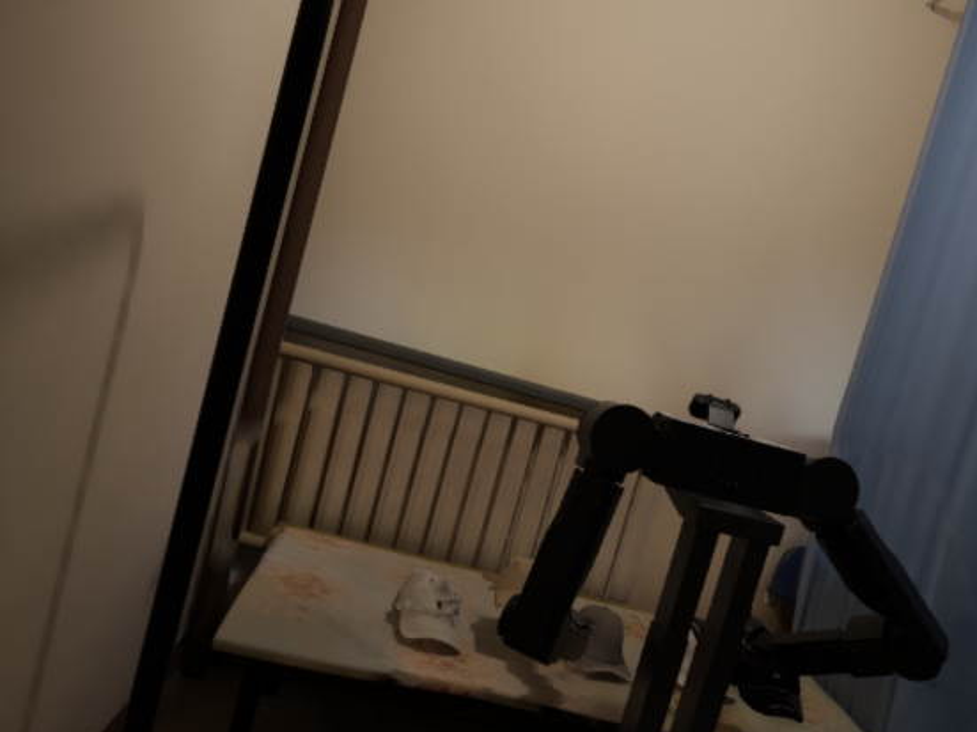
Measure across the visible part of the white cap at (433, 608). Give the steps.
True size ~ 14.5 cm
Opposite edges: (395, 597), (457, 615)
Apparent size = sqrt((457 - 395)**2 + (615 - 597)**2) = 65 px
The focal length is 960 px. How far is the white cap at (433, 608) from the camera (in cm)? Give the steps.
Depth = focal length * true size / apparent size = 960 * 14.5 / 65 = 214.2 cm
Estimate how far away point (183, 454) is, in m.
2.280
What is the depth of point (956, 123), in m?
2.559
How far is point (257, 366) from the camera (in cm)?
270.3
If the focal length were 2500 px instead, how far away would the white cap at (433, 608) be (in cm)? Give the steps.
Depth = focal length * true size / apparent size = 2500 * 14.5 / 65 = 557.7 cm
